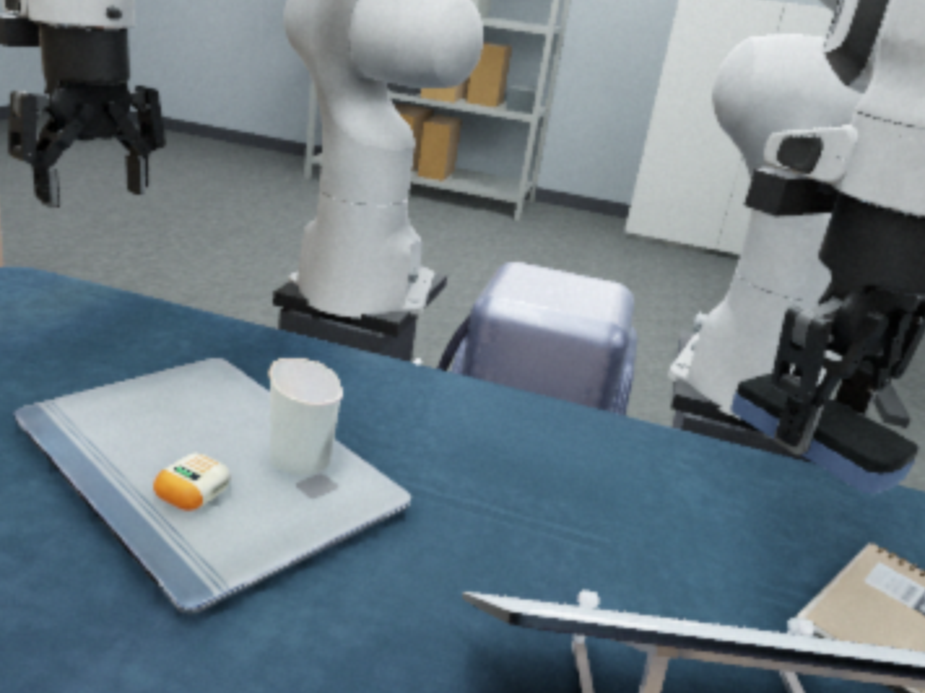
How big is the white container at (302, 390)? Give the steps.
Real span ≈ 10.1 cm
Edge pixels: (305, 358), (305, 474)
Apparent span = 474 − 358 = 116 px
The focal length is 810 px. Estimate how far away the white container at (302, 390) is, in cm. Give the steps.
Depth = focal length × real span ÷ apparent span = 810 × 10.1 ÷ 116 = 70.5 cm
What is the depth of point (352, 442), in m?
0.755
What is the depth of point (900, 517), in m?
0.750
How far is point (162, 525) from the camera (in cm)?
59.5
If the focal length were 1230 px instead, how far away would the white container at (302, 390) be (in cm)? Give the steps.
Depth = focal length × real span ÷ apparent span = 1230 × 10.1 ÷ 116 = 107.1 cm
